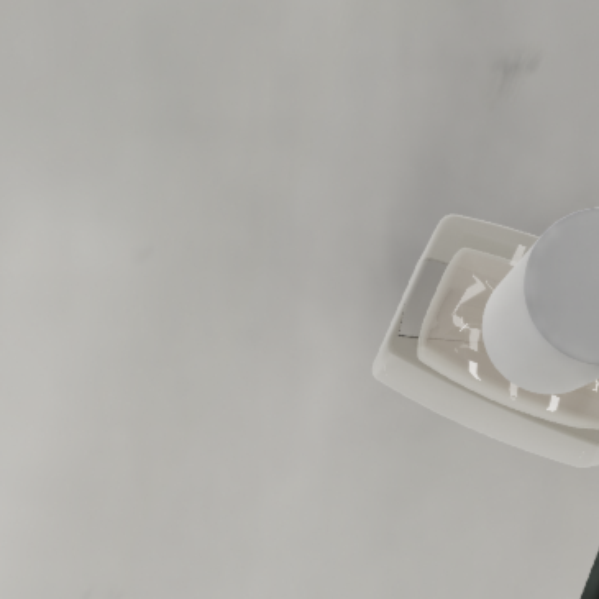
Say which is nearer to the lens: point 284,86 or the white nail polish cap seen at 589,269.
The white nail polish cap seen at 589,269

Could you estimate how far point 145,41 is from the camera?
Approximately 21.8 cm

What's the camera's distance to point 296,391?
Approximately 21.4 cm

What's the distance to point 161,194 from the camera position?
Approximately 21.6 cm

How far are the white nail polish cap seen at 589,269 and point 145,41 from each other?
Approximately 9.2 cm

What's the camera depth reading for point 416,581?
Approximately 21.2 cm

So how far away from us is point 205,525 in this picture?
Approximately 21.3 cm

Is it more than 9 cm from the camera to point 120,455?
Yes

